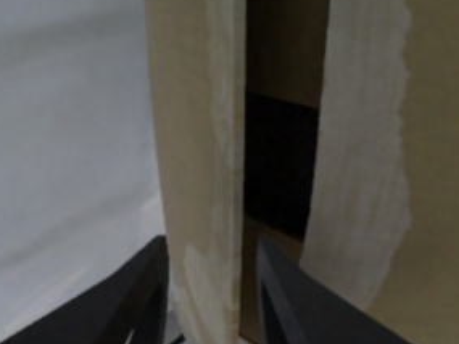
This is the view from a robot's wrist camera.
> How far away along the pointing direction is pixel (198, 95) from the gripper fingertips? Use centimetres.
Approximately 3.6 cm
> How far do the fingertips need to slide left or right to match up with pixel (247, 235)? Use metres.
Right 0.018 m
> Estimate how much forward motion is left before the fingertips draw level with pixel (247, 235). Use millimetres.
Approximately 73 mm
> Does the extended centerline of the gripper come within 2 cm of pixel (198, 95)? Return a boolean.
False
